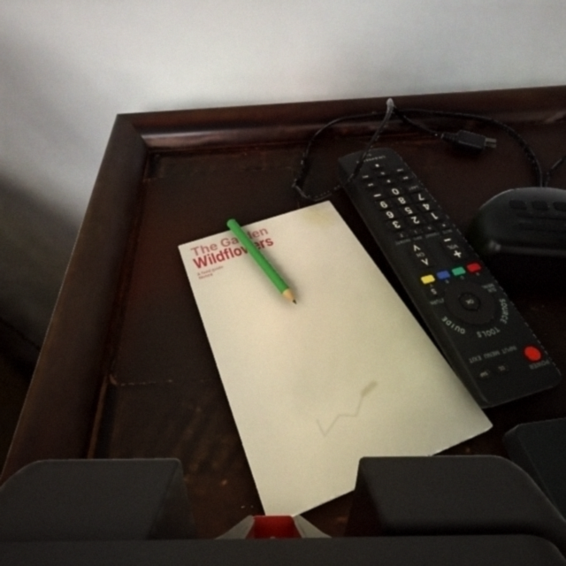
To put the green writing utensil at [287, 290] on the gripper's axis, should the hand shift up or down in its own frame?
In the end effector's frame, the vertical direction toward the green writing utensil at [287, 290] is up.
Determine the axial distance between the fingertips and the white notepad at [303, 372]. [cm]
Around 8 cm forward.
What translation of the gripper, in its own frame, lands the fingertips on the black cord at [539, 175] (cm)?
It's 23 cm right, 12 cm up and 23 cm forward in the gripper's frame.
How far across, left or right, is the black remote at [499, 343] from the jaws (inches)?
My estimate is 5 in right.
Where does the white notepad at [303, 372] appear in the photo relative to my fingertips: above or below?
In the photo, the white notepad at [303, 372] is above the fingertips.
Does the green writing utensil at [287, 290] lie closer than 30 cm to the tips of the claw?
yep
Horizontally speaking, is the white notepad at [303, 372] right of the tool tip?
yep
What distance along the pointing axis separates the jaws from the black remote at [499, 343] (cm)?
Around 8 cm to go.
